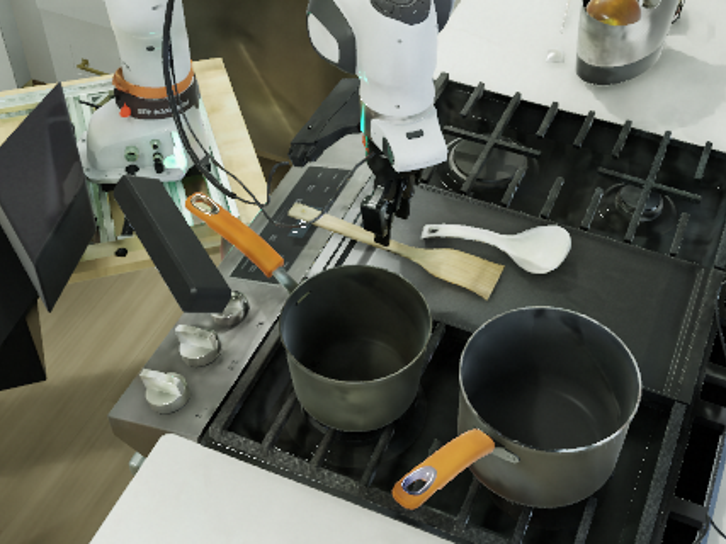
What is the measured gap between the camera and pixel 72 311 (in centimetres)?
250.5

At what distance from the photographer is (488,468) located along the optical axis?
1.06 m

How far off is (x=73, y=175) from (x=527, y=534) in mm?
879

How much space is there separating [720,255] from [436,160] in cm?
45.4

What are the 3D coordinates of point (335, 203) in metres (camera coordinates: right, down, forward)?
(-0.039, -0.099, 1.449)

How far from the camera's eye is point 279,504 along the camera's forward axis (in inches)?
44.24

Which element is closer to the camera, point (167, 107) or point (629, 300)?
point (629, 300)

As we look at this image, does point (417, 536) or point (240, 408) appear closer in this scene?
point (417, 536)

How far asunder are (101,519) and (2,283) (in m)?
0.77

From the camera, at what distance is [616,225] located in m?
1.46

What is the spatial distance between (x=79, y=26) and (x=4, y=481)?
1.22 m

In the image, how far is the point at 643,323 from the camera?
127.2 centimetres

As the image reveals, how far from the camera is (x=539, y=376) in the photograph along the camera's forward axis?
1191mm

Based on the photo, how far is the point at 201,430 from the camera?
46.32 inches

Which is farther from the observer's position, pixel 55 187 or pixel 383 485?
pixel 55 187

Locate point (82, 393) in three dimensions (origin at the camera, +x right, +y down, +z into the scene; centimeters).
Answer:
(-64.8, 28.1, 233.8)

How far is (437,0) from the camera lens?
3.860ft
